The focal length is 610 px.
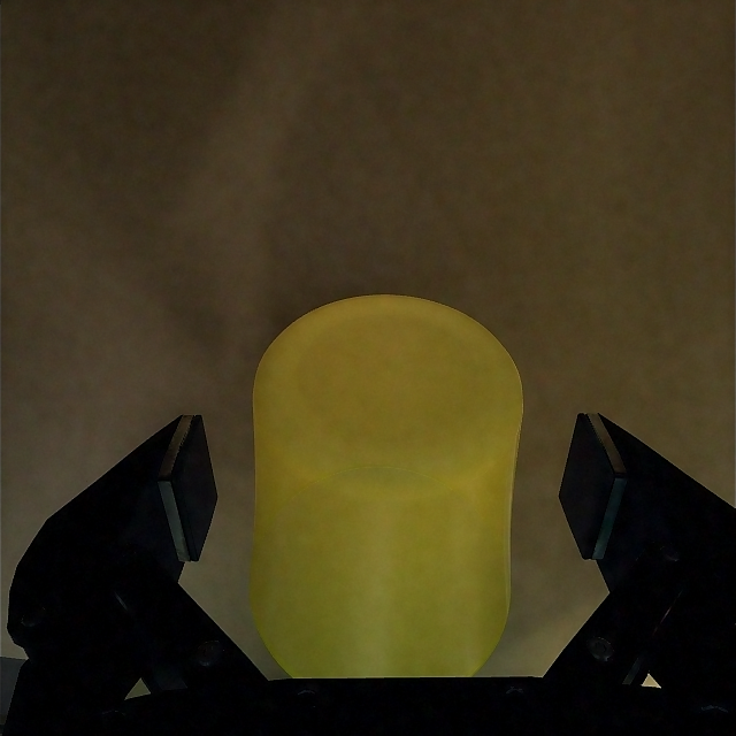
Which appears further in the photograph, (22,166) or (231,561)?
(231,561)

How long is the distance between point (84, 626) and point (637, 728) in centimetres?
8.7

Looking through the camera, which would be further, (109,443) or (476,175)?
(109,443)

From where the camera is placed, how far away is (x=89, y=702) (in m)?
0.10

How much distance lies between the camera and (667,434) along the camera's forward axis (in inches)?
9.69

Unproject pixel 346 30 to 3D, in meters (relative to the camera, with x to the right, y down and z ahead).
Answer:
(-0.003, -0.054, 0.098)

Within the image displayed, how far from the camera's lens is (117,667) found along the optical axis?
0.370ft

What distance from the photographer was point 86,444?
166 mm

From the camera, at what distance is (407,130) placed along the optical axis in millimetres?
114

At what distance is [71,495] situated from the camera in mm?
183

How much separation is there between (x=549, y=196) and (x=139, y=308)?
93 mm

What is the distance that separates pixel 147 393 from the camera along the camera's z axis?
0.15 m

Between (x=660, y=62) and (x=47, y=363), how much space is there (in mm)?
143

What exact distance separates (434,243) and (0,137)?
0.277 ft

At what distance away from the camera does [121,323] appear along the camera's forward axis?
0.14 m

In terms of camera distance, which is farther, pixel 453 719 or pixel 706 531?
pixel 706 531

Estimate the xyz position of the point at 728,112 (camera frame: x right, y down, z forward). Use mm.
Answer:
(76, -54, 127)
